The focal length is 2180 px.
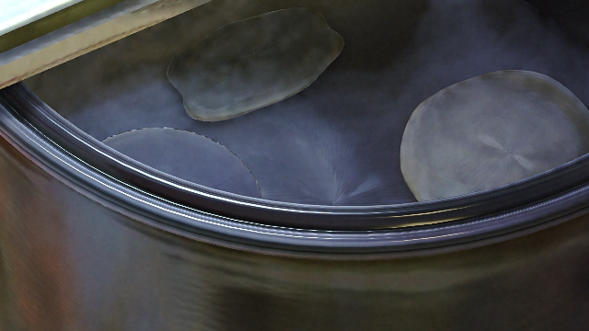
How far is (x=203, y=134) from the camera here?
1.538 m

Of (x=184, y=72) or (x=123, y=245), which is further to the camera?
(x=184, y=72)

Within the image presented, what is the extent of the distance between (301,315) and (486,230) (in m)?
0.116

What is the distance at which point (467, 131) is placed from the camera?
152.9 centimetres

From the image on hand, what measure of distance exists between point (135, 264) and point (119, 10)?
133mm

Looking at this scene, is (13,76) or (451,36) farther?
(451,36)

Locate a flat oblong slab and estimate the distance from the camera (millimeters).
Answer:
(248,61), 1555 millimeters

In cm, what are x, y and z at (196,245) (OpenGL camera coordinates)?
(-4.9, -4.0, -109.6)

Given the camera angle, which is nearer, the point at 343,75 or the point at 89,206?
the point at 89,206

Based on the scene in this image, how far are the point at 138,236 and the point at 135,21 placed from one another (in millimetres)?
113

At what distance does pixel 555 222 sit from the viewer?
42.75 inches

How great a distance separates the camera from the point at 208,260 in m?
1.105

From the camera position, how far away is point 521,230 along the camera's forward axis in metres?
1.080

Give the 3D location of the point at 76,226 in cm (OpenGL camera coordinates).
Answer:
(-11.4, -3.2, -114.2)

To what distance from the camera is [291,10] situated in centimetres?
158.8

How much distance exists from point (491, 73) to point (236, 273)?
0.504 m

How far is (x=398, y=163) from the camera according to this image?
152.2cm

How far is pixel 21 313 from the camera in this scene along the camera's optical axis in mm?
1285
